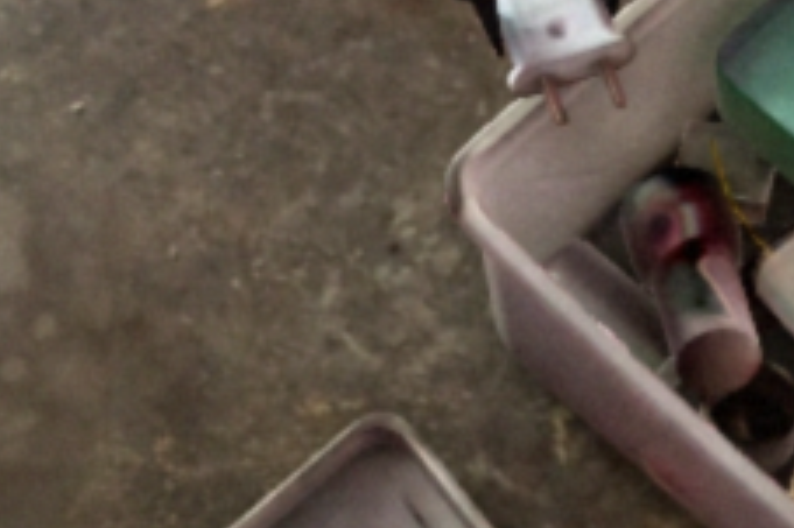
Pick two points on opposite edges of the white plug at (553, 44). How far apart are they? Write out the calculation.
Physical size ≈ 3.1 cm
Opposite edges: (511, 52), (618, 33)
Size in pixels = √((618 − 511)² + (52 − 33)²) = 109 px
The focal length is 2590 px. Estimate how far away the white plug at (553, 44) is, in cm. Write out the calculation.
Distance = focal length × physical size ÷ size in pixels = 2590 × 3.1 ÷ 109 = 73.7 cm
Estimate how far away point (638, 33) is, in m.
0.789
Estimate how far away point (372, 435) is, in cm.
82.8
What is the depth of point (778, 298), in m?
0.800
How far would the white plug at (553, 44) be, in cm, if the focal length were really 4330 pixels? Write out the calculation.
Distance = focal length × physical size ÷ size in pixels = 4330 × 3.1 ÷ 109 = 123.1 cm
